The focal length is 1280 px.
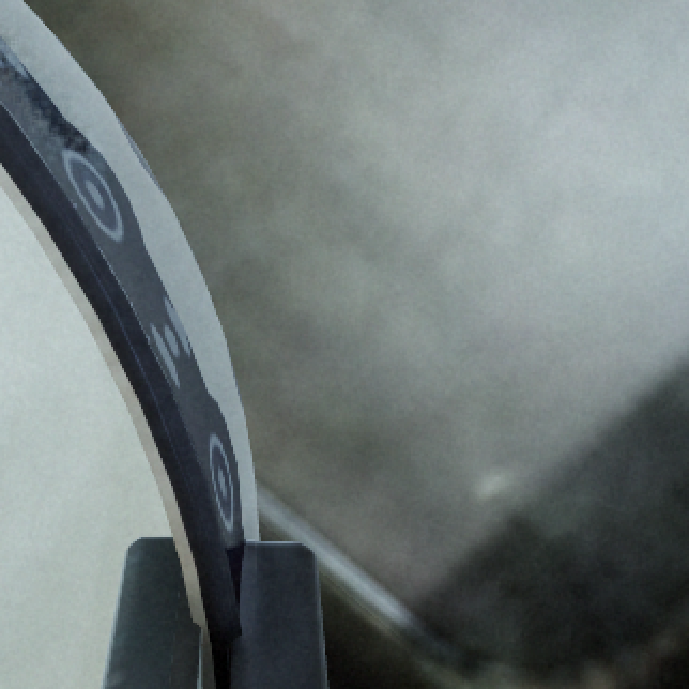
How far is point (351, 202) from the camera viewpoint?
0.333m

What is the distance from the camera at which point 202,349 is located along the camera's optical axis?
0.101 meters

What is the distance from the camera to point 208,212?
13.33 inches

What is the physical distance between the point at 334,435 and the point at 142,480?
20.3 cm

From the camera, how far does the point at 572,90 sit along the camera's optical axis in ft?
1.040

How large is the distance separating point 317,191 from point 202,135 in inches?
1.31

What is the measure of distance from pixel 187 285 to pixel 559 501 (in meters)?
0.262

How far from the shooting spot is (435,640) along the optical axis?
0.369 meters

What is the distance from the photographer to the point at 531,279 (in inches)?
13.10

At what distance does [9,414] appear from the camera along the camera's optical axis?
0.548ft

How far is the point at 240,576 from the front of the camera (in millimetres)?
97

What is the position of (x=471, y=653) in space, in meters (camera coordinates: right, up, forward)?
(0.036, -0.089, 0.369)

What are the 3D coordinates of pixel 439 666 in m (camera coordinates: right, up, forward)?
(0.027, -0.092, 0.368)

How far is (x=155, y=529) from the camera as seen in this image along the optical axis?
0.150 m

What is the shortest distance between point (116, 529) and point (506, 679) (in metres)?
0.235

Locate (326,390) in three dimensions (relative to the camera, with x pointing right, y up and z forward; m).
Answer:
(-0.005, -0.013, 0.350)

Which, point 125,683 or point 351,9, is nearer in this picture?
point 125,683

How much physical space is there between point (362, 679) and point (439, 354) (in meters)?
0.090
